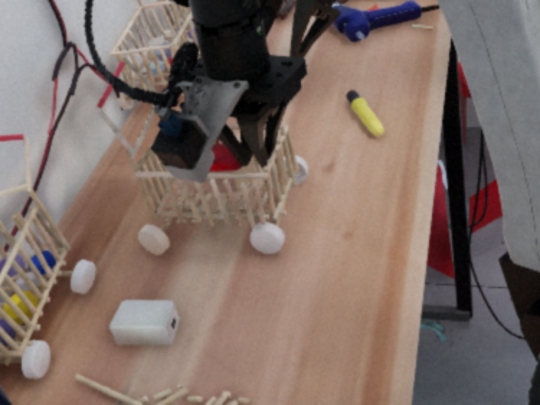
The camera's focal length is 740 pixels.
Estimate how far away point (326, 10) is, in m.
0.824
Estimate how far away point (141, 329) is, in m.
0.617
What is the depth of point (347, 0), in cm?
107.0
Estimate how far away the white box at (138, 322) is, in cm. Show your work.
Actual size ≈ 5.7 cm
Edges: (111, 322), (178, 322)
Size in pixels = 178 − 111 = 67 px
Depth = focal length × actual size ÷ size in pixels = 740 × 5.7 ÷ 67 = 63.0 cm
